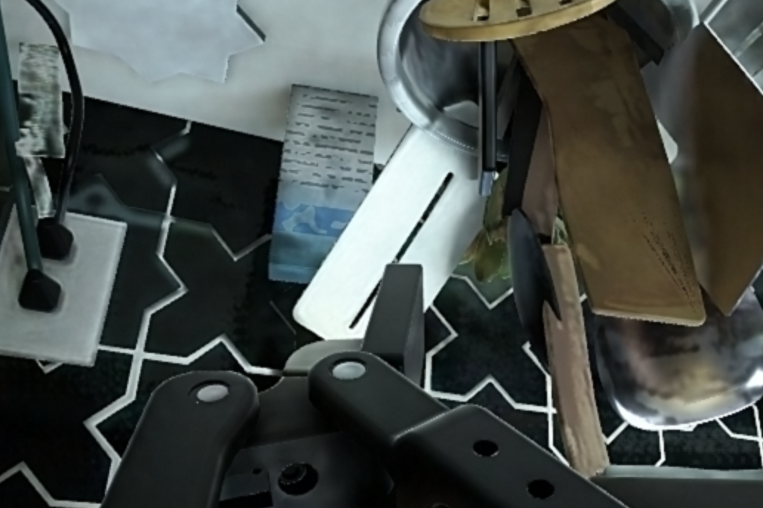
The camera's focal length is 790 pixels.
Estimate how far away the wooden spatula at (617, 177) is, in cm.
33.8
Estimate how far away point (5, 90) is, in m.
0.437
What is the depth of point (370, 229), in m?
0.407
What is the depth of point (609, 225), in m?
0.313
